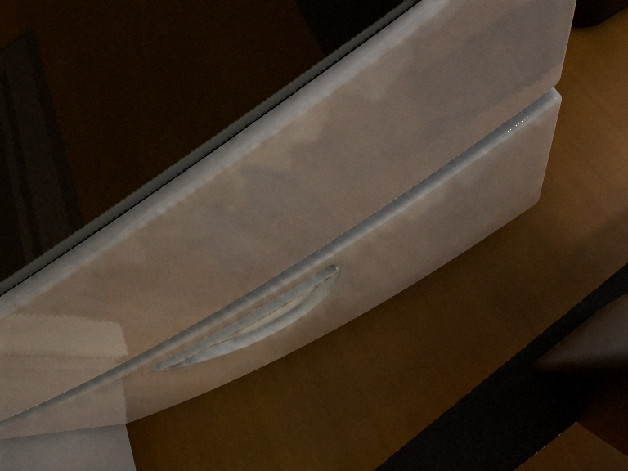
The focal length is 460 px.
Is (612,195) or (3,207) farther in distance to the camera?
(612,195)

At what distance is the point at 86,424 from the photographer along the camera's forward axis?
540 mm

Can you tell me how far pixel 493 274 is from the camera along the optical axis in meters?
0.584

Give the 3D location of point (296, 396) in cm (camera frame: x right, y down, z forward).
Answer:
(-2.4, 22.5, 63.4)

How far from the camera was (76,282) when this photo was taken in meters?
0.241

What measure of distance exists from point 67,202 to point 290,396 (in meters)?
0.502

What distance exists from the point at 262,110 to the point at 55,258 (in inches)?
5.20

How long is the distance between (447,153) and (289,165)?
0.129m

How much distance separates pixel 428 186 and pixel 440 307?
11.92 inches

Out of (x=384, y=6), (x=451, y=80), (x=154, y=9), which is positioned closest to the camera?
(x=154, y=9)

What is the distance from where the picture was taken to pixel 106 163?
19.3 cm

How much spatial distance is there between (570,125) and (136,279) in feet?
1.891

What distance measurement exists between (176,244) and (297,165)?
3.12 inches

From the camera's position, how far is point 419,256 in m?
0.456

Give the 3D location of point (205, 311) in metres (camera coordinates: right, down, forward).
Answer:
(-0.083, 0.058, 0.348)

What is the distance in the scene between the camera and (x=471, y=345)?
571 mm

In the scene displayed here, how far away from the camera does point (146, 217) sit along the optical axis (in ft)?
0.727

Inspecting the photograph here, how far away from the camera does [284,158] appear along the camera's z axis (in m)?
0.227

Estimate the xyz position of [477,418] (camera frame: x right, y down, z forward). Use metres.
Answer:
(0.146, 0.163, 0.408)

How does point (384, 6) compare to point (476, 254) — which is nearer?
point (384, 6)

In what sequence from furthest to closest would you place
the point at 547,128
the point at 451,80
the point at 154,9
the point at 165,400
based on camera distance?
1. the point at 165,400
2. the point at 547,128
3. the point at 451,80
4. the point at 154,9

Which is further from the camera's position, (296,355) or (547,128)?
(296,355)

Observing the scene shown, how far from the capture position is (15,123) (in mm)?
160
